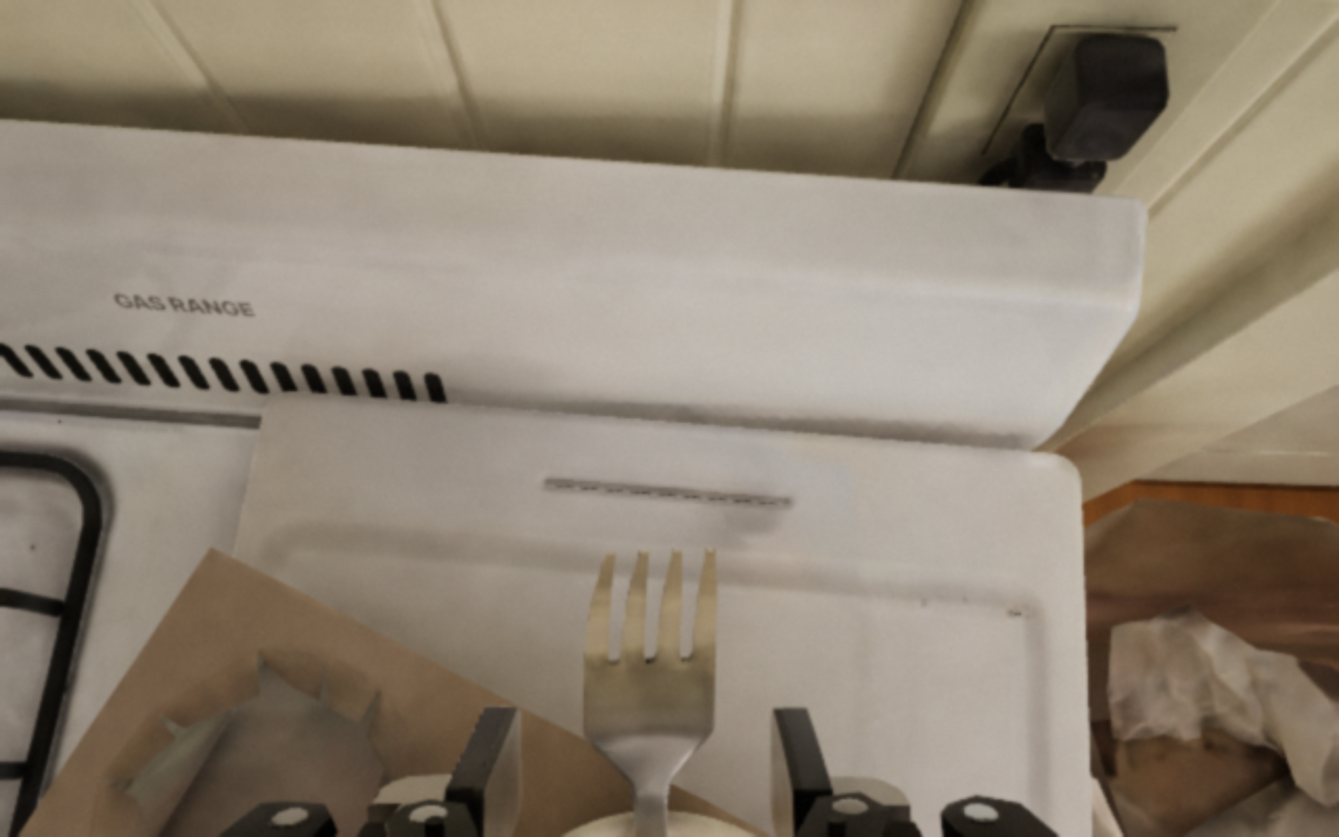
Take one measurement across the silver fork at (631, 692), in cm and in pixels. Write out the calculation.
Real span ≈ 2.7 cm
Edges: (584, 692), (715, 692)
Span in the image = 715 - 584 = 131 px
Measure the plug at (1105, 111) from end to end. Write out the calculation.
Real span ≈ 3.6 cm
Edges: (1105, 37), (1105, 161)
Span in the image = 161 - 37 = 124 px
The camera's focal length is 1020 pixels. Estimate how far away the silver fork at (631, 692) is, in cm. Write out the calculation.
Distance = focal length × real span / span in the image = 1020 × 2.7 / 131 = 21.0 cm
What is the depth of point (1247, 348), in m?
0.46
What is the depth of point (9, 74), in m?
0.33
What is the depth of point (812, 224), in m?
0.31
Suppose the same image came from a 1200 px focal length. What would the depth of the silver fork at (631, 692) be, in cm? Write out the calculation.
Distance = focal length × real span / span in the image = 1200 × 2.7 / 131 = 24.7 cm
